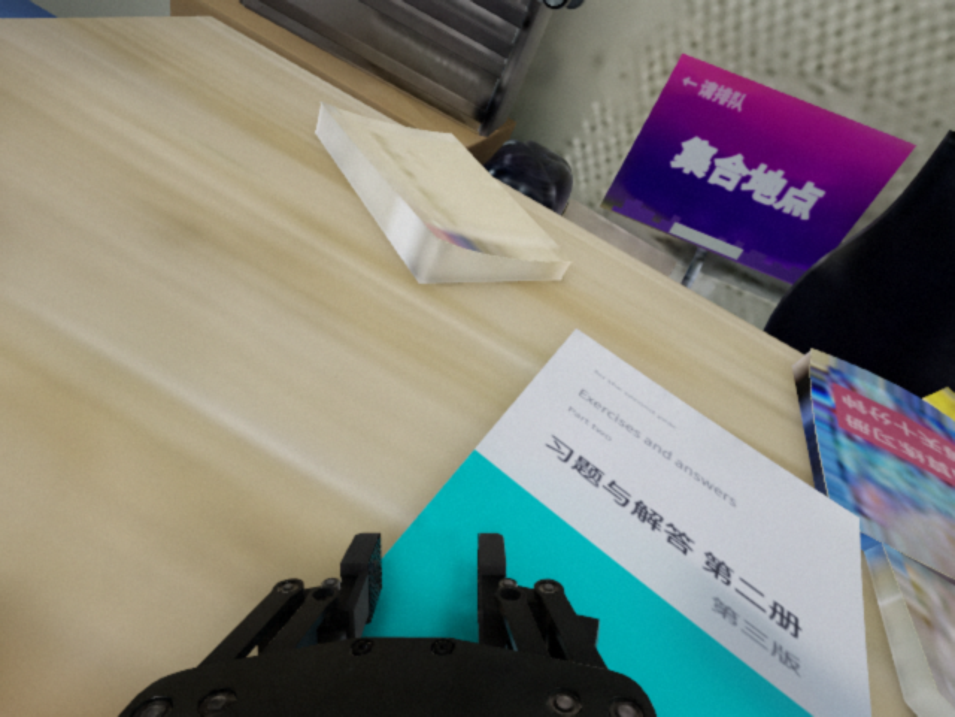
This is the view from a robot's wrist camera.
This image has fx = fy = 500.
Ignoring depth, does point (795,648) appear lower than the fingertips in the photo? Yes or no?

Yes

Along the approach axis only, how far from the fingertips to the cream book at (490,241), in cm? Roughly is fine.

21 centimeters

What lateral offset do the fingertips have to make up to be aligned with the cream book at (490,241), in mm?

24 millimeters right

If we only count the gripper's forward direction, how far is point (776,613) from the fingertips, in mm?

59 millimeters

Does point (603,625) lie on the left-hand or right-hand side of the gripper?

Right

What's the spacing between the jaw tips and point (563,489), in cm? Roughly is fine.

9 centimeters

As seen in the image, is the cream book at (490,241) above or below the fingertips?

Above

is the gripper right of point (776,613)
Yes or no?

No

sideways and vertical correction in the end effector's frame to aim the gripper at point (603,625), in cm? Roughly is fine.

6 centimeters right and 4 centimeters down

